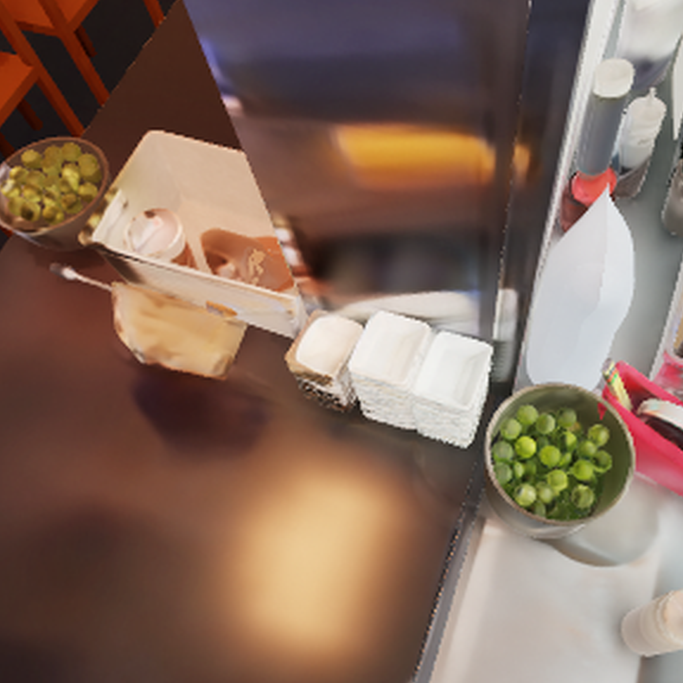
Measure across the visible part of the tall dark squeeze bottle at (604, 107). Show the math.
True span: about 14.8 cm
Edge pixels: (588, 175), (617, 59)
Span in pixels = sqrt((617 - 588)^2 + (175 - 59)^2) = 120 px
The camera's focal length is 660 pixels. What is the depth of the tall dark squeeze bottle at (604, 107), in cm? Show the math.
Depth = focal length * true span / span in pixels = 660 * 14.8 / 120 = 81.4 cm
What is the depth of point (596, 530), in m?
0.770
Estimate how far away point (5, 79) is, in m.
1.719
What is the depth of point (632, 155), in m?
0.904
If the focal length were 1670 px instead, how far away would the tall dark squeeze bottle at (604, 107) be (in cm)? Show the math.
Depth = focal length * true span / span in pixels = 1670 * 14.8 / 120 = 206.0 cm
